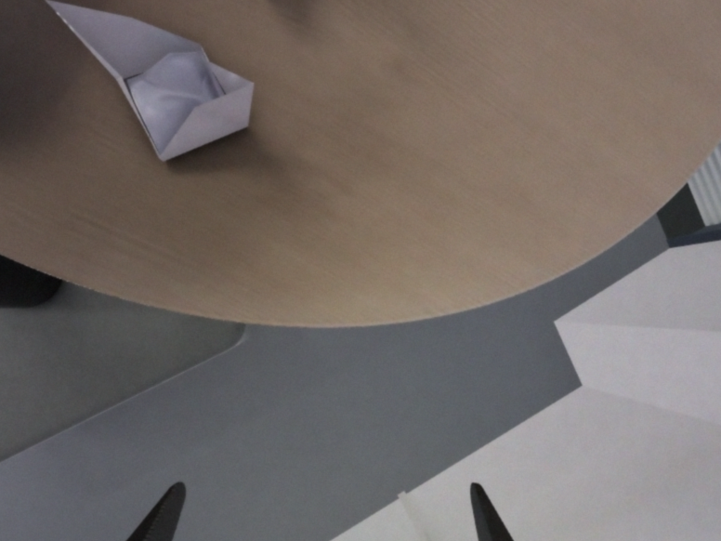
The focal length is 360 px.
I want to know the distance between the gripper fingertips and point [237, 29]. Roughly 26.2 centimeters.
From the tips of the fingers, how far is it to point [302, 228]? Roughly 15.8 centimeters.
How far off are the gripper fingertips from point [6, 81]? Roughly 27.9 centimeters.
